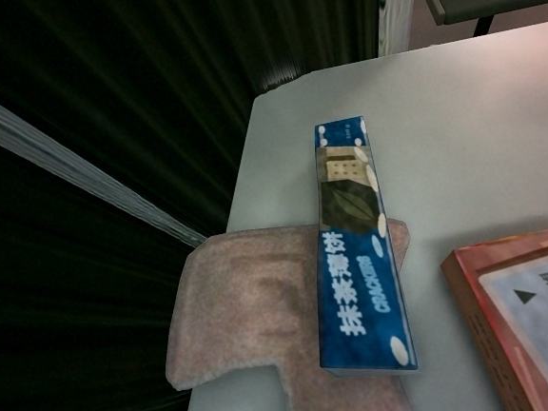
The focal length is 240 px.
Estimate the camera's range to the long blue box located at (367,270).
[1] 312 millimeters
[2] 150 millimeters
2
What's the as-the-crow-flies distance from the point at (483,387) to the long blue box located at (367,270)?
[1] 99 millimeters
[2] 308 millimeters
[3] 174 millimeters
1
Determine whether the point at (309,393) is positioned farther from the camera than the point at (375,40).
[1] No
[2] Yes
1
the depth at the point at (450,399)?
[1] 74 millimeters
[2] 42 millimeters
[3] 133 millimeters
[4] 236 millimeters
3
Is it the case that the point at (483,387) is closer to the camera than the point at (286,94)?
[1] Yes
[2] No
1
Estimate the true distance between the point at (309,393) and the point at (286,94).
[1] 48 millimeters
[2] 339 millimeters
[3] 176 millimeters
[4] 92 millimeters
2
